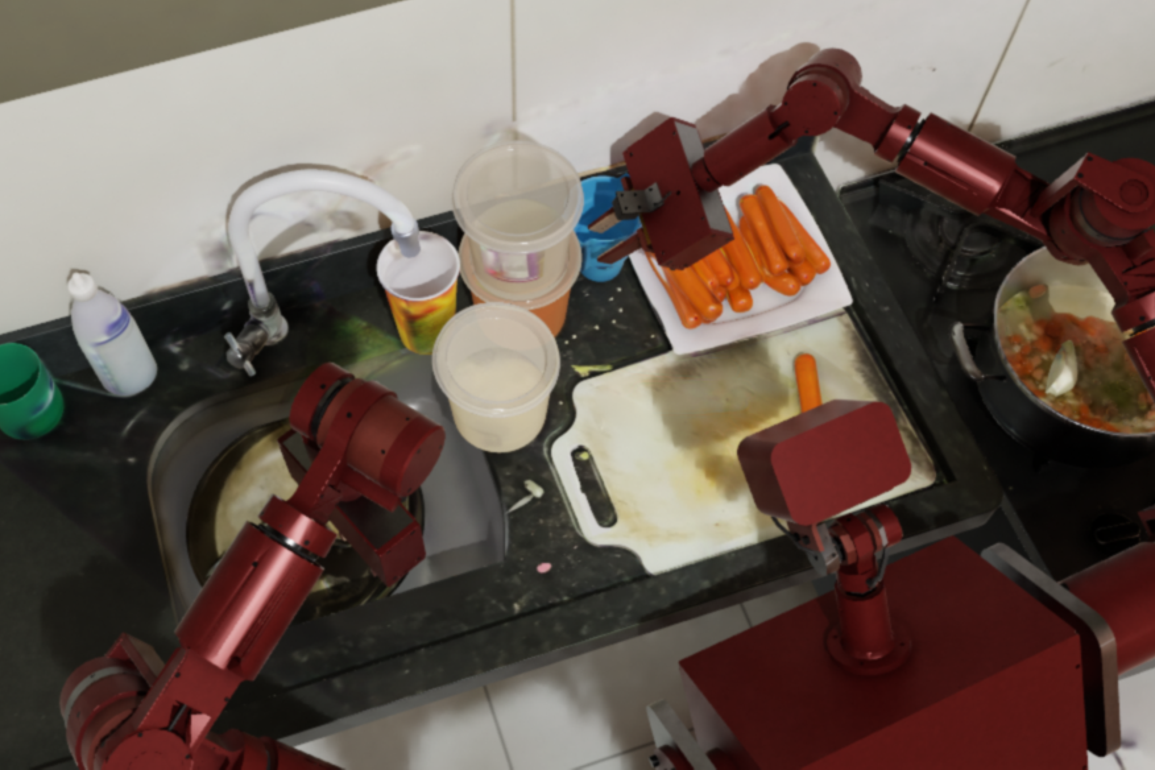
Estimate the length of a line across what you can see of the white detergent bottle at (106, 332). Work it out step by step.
Real size ~ 6.4 cm
Endpoints: (81, 347), (132, 317)
Size in the image = sqrt((132 - 81)**2 + (347 - 317)**2) = 59 px
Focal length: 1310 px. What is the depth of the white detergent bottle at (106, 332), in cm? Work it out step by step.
Depth = focal length * real size / size in the image = 1310 * 6.4 / 59 = 142.1 cm
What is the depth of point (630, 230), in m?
1.55
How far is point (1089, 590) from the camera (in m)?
1.16
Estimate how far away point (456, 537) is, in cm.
156.0
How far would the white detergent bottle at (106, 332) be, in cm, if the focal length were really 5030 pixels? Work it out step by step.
Depth = focal length * real size / size in the image = 5030 * 6.4 / 59 = 545.6 cm
